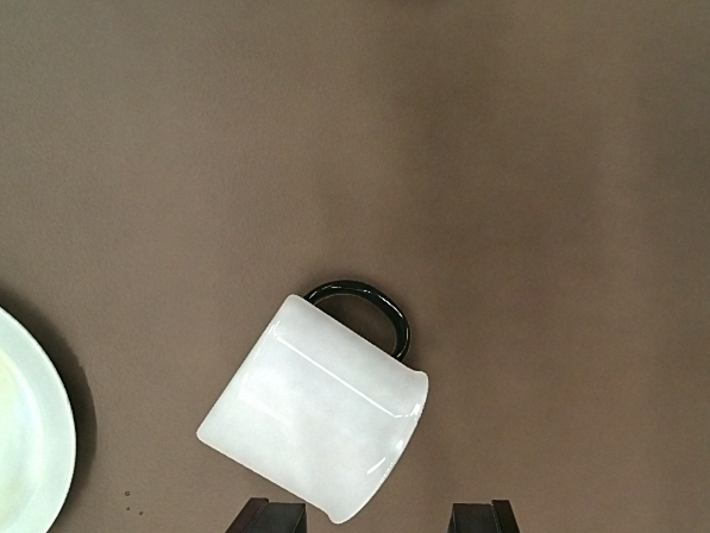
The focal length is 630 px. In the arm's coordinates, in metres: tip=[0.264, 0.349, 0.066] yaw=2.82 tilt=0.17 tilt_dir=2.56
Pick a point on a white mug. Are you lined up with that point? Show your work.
White mug: pixel (305, 412)
Spot straight below the gripper: (355, 392)
Gap right in the picture ~ -0.023 m
Gap up in the picture ~ -0.007 m
Picture right, in the arm's axes = (cos(yaw), sin(yaw)) = (cos(2.82), sin(2.82)) = (-0.949, 0.316)
Picture up, in the arm's axes = (-sin(yaw), cos(yaw)) = (-0.316, -0.949)
Move = gap right * picture right + gap up * picture up = -0.023 * (-0.949, 0.316) + (-0.007) * (-0.316, -0.949) = (0.024, -0.001) m
Goal = tip + move = (0.264, 0.349) + (0.024, -0.001) = (0.288, 0.348) m
Length of the move = sqrt(0.024**2 + (-0.001)**2) = 0.024 m
Lined up (within 0.02 m)? 0.024 >= 0.02, so no
